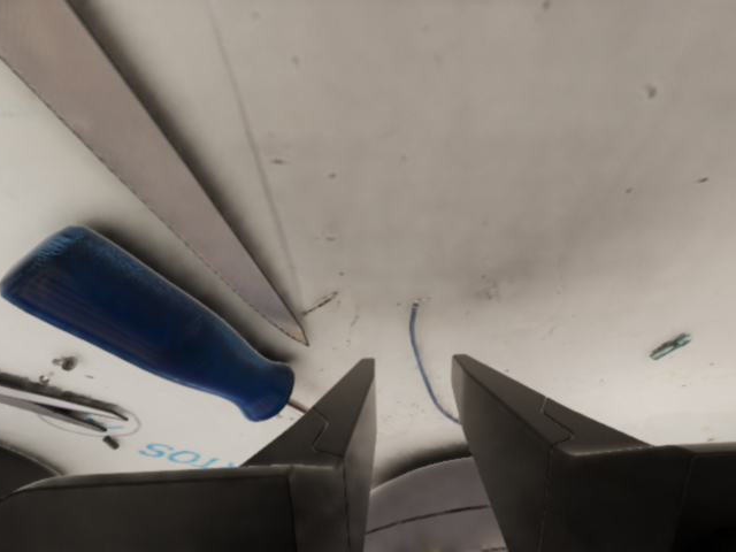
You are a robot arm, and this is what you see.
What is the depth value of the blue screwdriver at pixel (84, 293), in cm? That's 8.5 cm.
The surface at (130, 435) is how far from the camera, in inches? Approximately 7.4 in.
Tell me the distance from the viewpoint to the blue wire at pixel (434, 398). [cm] The blue wire at pixel (434, 398) sits about 16.0 cm away.
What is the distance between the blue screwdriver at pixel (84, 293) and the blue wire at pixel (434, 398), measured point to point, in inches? Estimated: 5.3 in.
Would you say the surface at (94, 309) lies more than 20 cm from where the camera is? No
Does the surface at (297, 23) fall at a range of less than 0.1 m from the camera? Yes
